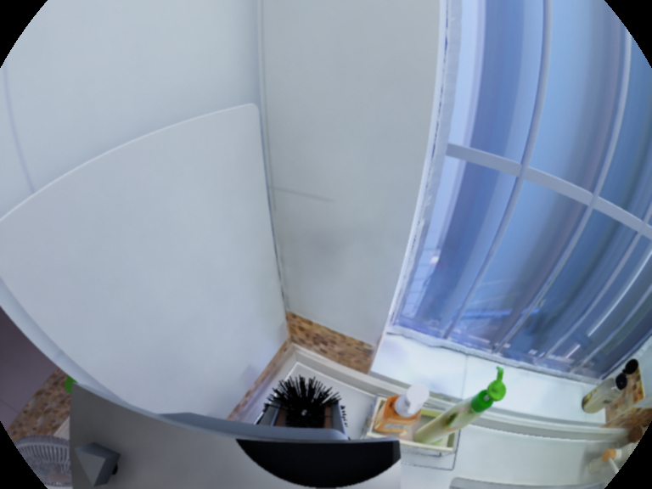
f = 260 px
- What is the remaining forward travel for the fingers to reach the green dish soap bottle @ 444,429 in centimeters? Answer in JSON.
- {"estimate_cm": 24.9}
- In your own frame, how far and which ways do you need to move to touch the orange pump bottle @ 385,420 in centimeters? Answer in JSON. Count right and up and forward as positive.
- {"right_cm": 11.9, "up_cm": -19.9, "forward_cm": 31.8}
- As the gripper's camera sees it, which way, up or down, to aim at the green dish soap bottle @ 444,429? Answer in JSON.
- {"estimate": "down"}
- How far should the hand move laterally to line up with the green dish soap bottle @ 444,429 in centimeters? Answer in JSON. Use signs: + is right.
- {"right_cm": 20.7}
